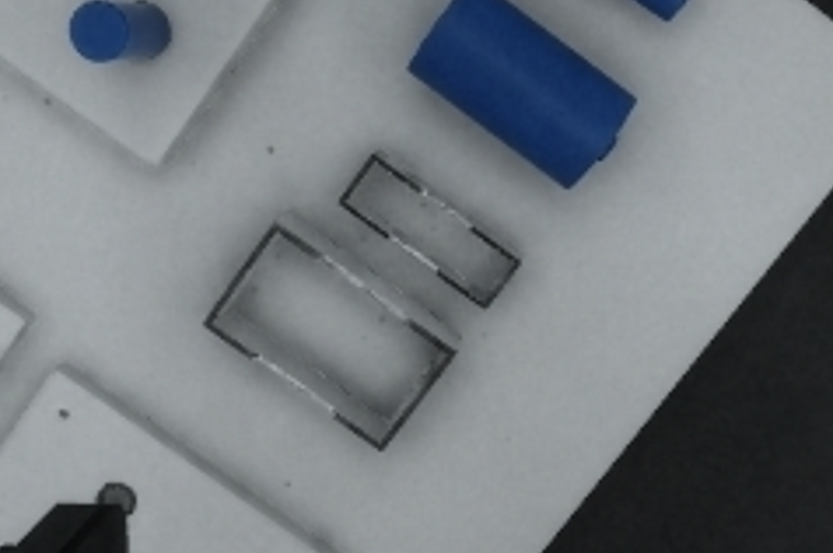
**Question:** what is distance of the blue short cylinder @ column 134, row 26 to the camera
Answer in mm.
**Answer:** The blue short cylinder @ column 134, row 26 sits about 332 mm away.

**Question:** How wide does the hand have to open to take the large blue cylinder @ column 554, row 113? Answer in mm.
**Answer:** That'd be about 33 mm.

**Question:** Need the large blue cylinder @ column 554, row 113's length. Answer in mm.
**Answer:** Roughly 59 mm.

**Question:** please estimate depth for the large blue cylinder @ column 554, row 113
Answer in mm.
**Answer:** Estimated at 342 mm.

